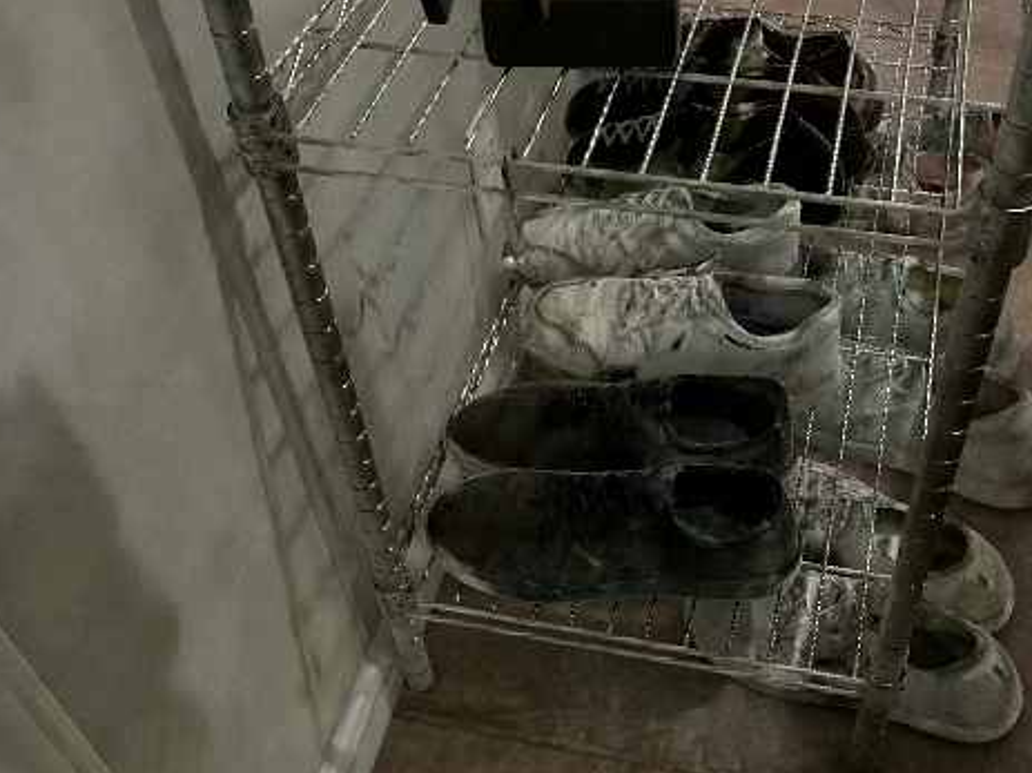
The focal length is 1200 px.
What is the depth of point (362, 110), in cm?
83.8
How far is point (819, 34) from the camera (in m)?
1.288
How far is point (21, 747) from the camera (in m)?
0.514
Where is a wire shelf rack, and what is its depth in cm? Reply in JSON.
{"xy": [1001, 239], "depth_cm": 55.2}
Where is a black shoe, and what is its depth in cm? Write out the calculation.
Position in the image: (703, 553)
Edge pixels: (426, 535), (802, 531)
Apparent span = sqrt((802 - 426)^2 + (535 - 531)^2) = 376 px
Physical span ≈ 28.3 cm
Depth = focal length * physical span / apparent span = 1200 * 28.3 / 376 = 90.3 cm
